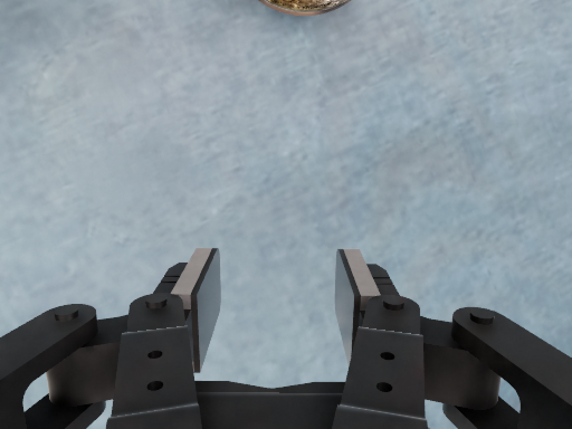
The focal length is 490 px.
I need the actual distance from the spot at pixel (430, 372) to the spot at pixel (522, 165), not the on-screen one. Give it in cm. 20.4 cm
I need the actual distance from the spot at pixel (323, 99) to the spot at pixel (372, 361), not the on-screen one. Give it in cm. 20.5 cm
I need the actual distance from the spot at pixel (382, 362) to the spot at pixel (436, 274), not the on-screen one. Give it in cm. 20.9 cm
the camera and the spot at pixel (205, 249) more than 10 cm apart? Yes
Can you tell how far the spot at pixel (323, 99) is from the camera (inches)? 10.6 in
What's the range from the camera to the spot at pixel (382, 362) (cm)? 8.3 cm
